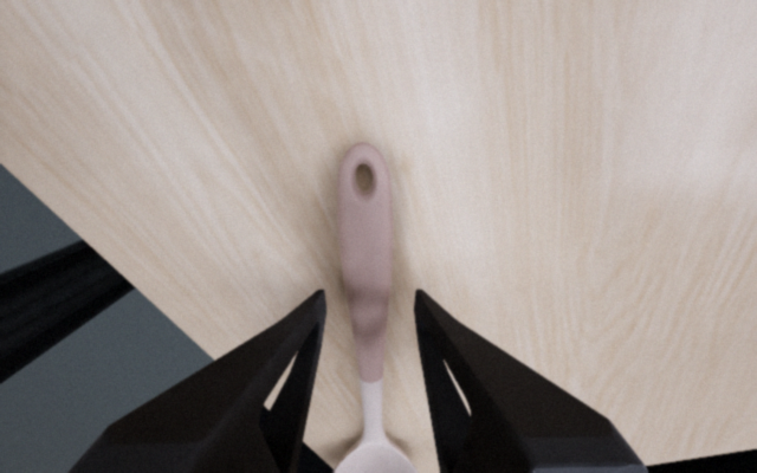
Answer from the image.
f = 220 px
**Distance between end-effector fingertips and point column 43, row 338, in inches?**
17.7 inches

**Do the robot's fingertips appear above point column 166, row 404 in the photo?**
yes

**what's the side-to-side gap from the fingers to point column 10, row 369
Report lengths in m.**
0.404 meters left

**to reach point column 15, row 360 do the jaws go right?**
no

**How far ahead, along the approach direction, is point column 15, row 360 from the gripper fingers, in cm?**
8.3 centimeters

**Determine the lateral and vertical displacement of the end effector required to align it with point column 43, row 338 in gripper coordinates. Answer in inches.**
16.0 inches left, 6.2 inches down

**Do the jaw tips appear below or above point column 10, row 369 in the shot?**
above

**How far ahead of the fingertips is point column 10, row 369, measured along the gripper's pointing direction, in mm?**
74 millimeters

